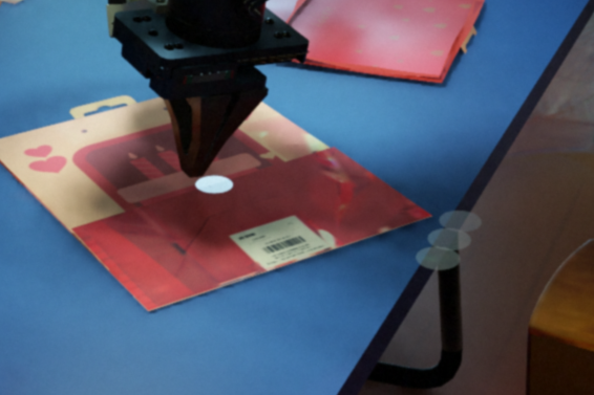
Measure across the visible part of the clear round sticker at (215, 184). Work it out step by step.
Actual size: about 2.4 cm
Edge pixels: (195, 184), (232, 184)
Apparent size = 232 - 195 = 37 px
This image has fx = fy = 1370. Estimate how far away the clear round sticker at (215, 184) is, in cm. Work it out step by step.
Depth = focal length * actual size / apparent size = 1370 * 2.4 / 37 = 88.9 cm
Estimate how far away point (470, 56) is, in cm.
106.0
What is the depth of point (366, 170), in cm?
89.0
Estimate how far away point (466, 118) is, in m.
0.96
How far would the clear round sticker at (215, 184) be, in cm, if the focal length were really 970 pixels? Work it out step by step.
Depth = focal length * actual size / apparent size = 970 * 2.4 / 37 = 62.9 cm
